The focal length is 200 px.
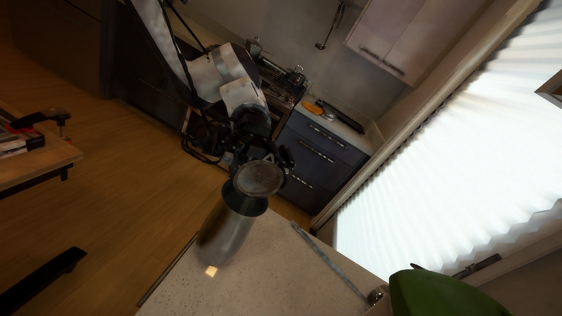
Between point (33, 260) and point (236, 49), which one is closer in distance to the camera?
point (236, 49)

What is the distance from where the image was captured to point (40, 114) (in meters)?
0.543

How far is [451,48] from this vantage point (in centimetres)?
141.6

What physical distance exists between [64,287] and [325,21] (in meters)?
2.380

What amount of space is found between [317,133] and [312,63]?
0.796 meters

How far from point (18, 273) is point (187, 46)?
153.0 centimetres

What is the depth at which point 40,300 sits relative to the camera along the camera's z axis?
84.1 centimetres

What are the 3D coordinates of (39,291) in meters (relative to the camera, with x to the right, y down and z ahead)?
(-0.910, 0.504, 0.772)

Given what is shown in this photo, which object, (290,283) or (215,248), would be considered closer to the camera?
(215,248)

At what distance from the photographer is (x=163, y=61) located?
0.392 metres

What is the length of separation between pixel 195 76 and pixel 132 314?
1.143 meters

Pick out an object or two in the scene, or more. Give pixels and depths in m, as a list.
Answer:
- small metal strainer [256, 182]: 0.332 m
- drawer [309, 190]: 1.831 m

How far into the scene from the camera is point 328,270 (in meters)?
0.495

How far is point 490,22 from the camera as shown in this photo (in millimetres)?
1170

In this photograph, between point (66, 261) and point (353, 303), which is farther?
point (66, 261)

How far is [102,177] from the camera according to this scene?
4.431 ft

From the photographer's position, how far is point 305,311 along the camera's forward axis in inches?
15.57

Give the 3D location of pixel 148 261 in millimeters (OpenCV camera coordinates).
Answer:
(-726, 566, 1120)
